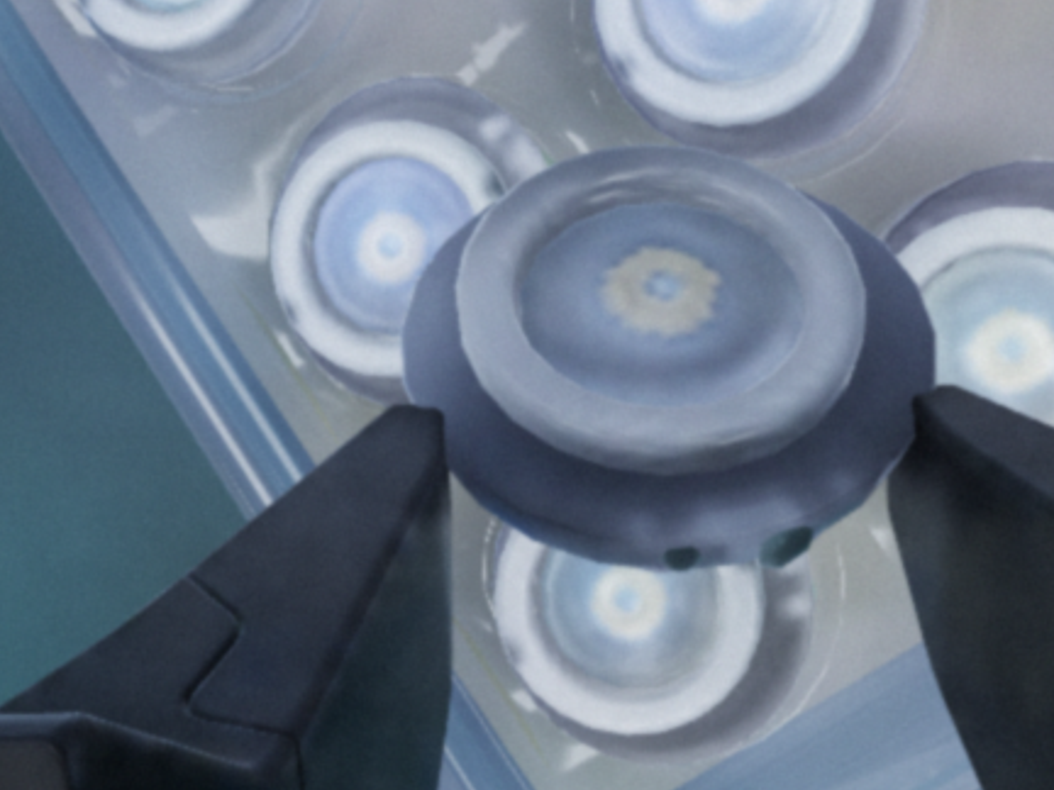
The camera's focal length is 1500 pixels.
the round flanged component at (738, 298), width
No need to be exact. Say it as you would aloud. four centimetres
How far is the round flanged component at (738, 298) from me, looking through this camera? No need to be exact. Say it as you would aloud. eleven centimetres
